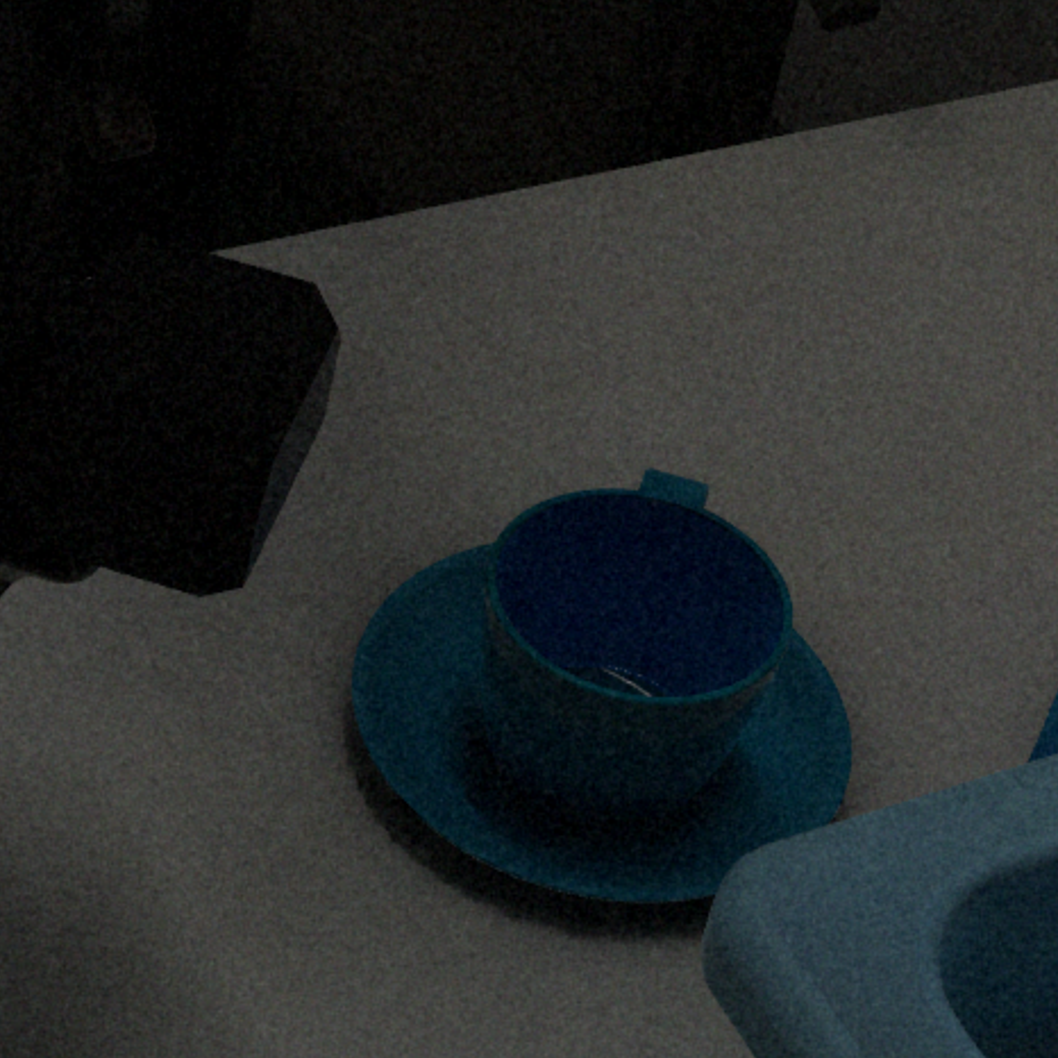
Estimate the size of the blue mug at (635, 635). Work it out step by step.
Actual size ≈ 6.5 cm
Edge pixels: (635, 490), (635, 826)
Size in pixels = 826 - 490 = 336 px
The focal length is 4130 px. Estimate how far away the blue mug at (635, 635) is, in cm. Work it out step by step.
Distance from the camera = focal length × actual size / size in pixels = 4130 × 6.5 / 336 = 79.9 cm
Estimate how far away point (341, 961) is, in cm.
77.2
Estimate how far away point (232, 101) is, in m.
1.14
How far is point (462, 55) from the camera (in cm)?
205.6
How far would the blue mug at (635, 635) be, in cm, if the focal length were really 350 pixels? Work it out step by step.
Distance from the camera = focal length × actual size / size in pixels = 350 × 6.5 / 336 = 6.8 cm
